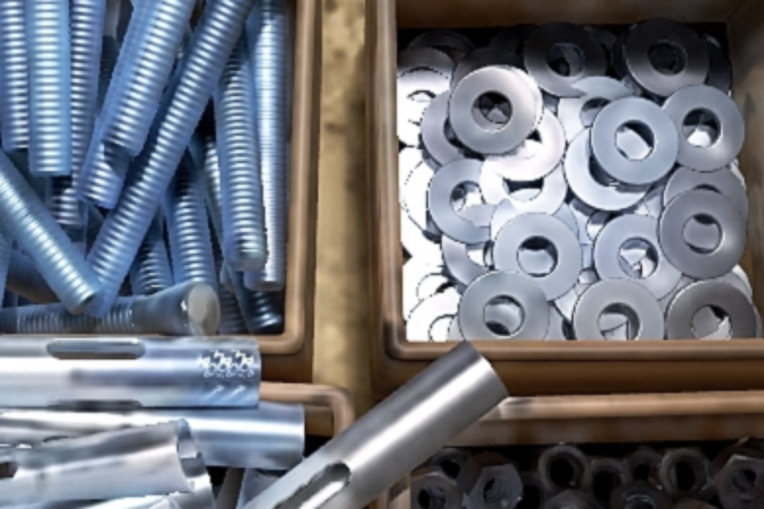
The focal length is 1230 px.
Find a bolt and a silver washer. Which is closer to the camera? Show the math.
Bolt: pixel (150, 48), depth: about 23.3 cm
Silver washer: pixel (464, 95), depth: about 33.6 cm
Compare the depths: 23.3 < 33.6
Answer: bolt
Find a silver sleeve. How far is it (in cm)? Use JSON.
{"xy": [393, 451], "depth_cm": 21.5}
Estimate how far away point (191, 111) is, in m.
0.24
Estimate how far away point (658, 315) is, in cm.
31.7
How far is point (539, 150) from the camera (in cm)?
33.7
